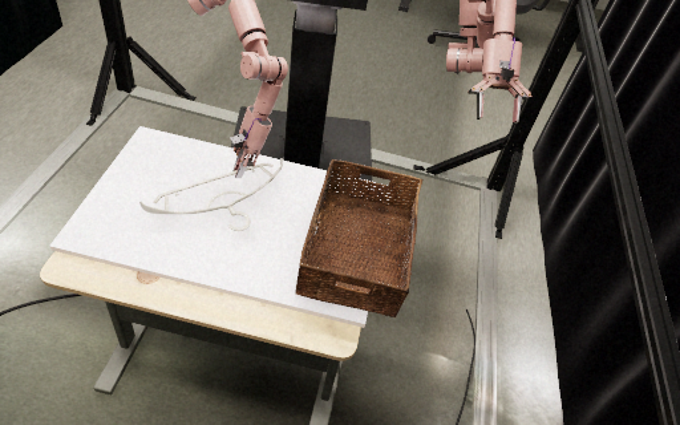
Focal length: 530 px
Operator: Before I do anything, I need to know how wide the brown wicker basket is.
Robot: 0.26 m.
